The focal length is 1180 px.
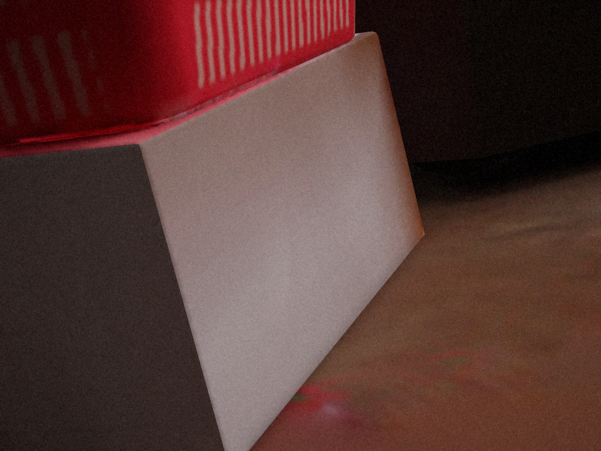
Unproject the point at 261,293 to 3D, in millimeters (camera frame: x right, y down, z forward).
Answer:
(-17, 30, 516)

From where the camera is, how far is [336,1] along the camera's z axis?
65.8 centimetres

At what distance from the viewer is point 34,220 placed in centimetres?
46.3

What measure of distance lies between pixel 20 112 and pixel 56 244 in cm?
5.9

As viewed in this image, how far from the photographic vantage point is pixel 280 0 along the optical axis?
576 millimetres

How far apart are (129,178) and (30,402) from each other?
0.111m

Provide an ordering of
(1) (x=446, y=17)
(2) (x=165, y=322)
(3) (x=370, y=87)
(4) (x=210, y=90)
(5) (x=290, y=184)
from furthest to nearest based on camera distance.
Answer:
(1) (x=446, y=17) → (3) (x=370, y=87) → (5) (x=290, y=184) → (4) (x=210, y=90) → (2) (x=165, y=322)

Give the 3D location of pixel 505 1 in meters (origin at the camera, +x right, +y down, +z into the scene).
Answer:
(0.138, -0.151, 0.798)

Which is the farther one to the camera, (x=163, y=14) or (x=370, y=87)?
(x=370, y=87)

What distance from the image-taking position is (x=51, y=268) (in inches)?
18.35

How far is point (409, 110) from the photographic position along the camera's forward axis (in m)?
0.830

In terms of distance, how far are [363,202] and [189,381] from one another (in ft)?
0.753

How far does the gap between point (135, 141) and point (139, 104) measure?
0.030 meters

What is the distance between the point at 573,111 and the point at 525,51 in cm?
5.6

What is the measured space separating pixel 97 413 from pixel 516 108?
43.7 cm

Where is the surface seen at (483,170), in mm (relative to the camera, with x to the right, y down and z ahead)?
(136, -41, 878)

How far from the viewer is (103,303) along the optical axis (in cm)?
46.2

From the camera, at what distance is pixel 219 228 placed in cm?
48.8

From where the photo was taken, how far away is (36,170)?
1.497 ft

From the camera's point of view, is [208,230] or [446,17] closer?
[208,230]

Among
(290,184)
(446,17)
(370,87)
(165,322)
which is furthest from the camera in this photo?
(446,17)

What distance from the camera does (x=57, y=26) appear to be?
45.9cm
